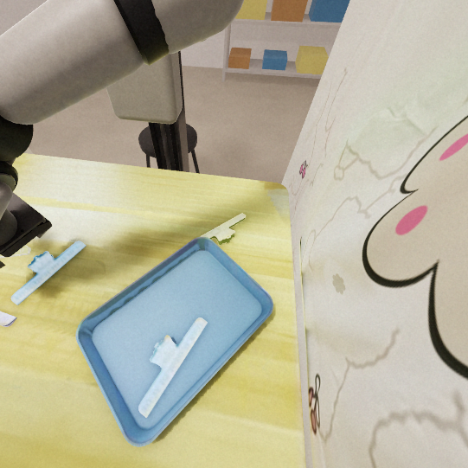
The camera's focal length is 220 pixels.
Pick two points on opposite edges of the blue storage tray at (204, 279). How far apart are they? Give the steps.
Physical span ≈ 19.2 cm
Edge pixels: (118, 293), (211, 379)
Apparent span = √((211 − 118)² + (379 − 293)²) = 127 px
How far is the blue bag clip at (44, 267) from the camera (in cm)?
44.9
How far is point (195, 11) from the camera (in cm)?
16.1
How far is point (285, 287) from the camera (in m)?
0.41
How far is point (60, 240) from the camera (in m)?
0.46
